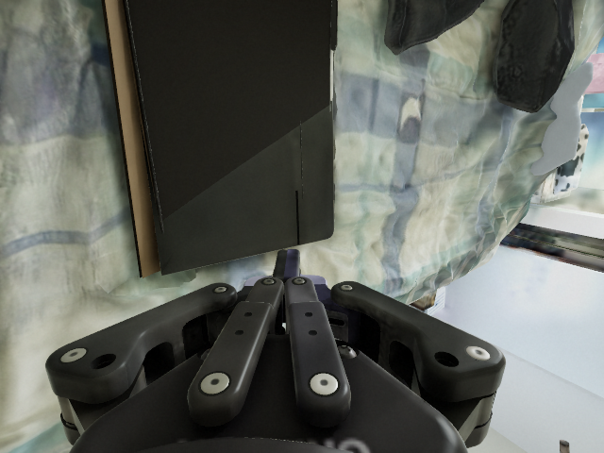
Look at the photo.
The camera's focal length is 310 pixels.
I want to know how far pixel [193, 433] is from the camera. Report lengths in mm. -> about 65 mm
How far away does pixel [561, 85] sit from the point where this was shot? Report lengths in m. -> about 0.695 m
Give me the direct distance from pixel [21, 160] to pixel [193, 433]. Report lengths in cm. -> about 24.9 cm
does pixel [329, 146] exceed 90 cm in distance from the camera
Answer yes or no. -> no
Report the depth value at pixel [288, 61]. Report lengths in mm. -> about 334 mm
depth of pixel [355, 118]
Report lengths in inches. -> about 16.4 in
